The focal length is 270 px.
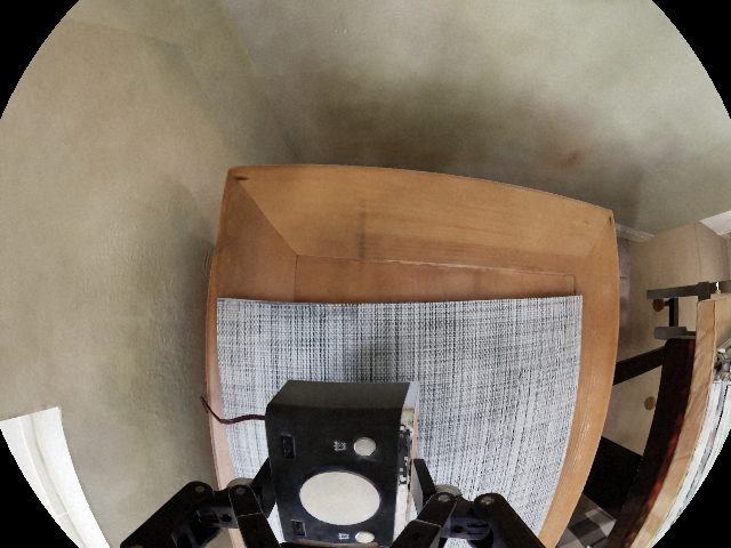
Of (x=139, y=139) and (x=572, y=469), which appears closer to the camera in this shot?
(x=139, y=139)

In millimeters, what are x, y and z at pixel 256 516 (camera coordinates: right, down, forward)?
(-40, 88, 66)

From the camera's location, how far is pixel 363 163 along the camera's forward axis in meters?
0.691

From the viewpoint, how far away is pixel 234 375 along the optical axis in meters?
0.195

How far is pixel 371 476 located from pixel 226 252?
0.197 metres

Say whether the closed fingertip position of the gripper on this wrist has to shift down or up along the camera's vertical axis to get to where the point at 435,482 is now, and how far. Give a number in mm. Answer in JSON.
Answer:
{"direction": "down", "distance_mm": 72}

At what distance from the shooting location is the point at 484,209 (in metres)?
0.216

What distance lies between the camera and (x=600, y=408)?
0.638ft

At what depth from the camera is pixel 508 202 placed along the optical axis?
0.218 meters

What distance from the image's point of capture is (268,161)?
1.622 feet

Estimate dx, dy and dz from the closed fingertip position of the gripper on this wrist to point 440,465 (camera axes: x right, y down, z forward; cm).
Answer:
(7.6, 5.2, 5.6)

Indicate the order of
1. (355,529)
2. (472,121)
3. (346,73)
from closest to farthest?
(355,529), (346,73), (472,121)

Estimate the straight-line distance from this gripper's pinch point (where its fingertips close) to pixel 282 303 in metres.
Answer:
0.126

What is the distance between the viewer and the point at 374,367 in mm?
201

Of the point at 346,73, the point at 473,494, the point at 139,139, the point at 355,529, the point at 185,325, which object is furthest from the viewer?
the point at 346,73

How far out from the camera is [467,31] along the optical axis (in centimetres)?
25.2

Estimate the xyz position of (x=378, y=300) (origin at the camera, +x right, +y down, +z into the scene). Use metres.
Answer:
(0.010, 0.021, 0.209)

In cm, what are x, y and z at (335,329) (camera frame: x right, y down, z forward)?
(-2.3, 4.2, 20.4)

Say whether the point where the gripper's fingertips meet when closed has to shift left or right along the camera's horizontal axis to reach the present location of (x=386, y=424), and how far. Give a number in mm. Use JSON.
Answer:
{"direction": "right", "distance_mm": 20}

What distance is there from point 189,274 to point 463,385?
1.027ft

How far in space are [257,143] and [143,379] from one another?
1.351ft

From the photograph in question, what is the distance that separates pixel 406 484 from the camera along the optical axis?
0.105 m

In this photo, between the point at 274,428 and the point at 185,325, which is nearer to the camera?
the point at 274,428

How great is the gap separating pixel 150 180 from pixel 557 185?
0.908 metres

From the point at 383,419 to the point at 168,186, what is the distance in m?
0.286

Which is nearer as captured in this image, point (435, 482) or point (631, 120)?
point (435, 482)

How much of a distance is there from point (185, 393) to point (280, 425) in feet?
0.819
